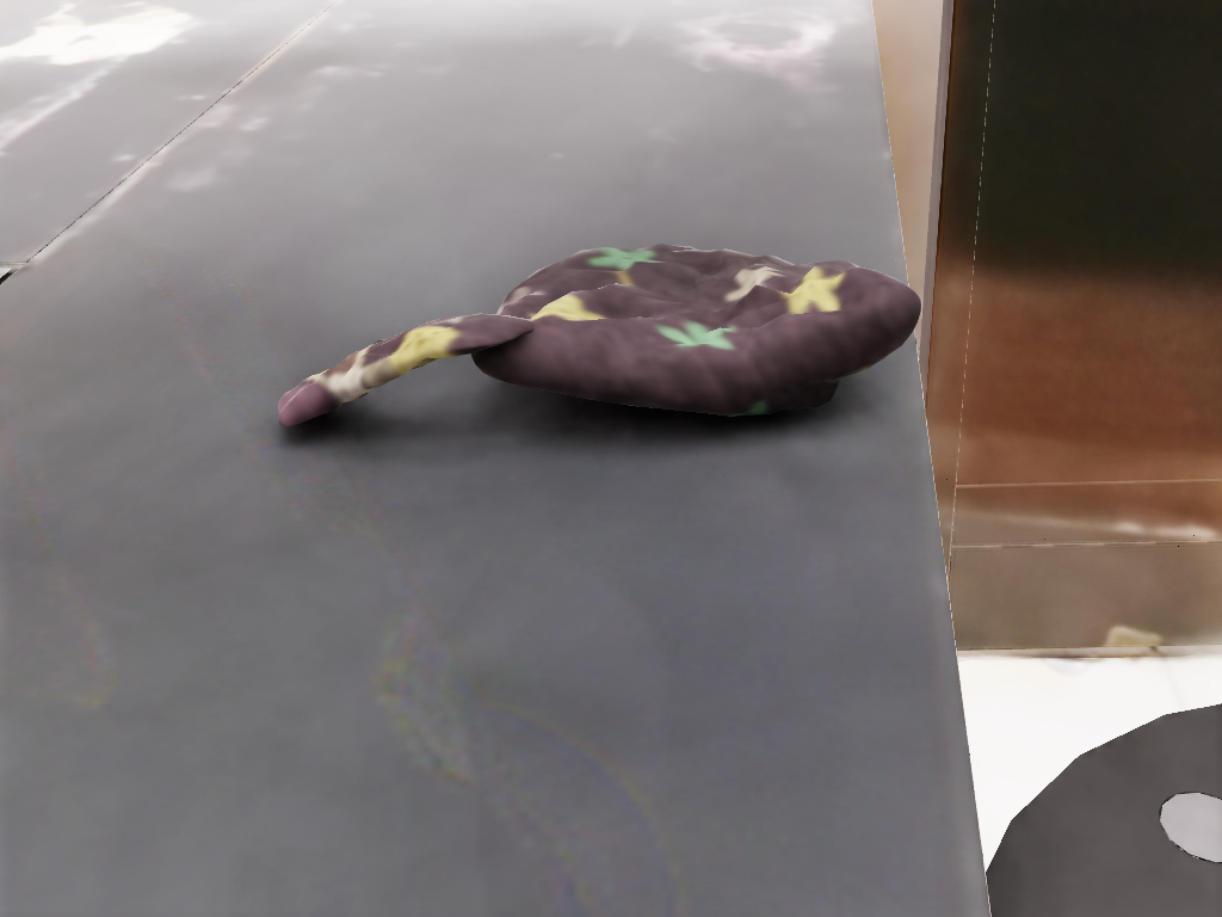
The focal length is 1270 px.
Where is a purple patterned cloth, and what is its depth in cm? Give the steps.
Pixel: (588, 344)
Edge pixels: (390, 336), (916, 325)
Apparent size = √((916 - 390)² + (336 - 325)²) = 526 px
Actual size ≈ 7.7 cm
Depth = focal length × actual size / apparent size = 1270 × 7.7 / 526 = 18.6 cm
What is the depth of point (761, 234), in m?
0.259
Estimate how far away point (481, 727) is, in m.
0.147
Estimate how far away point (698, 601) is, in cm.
16.4
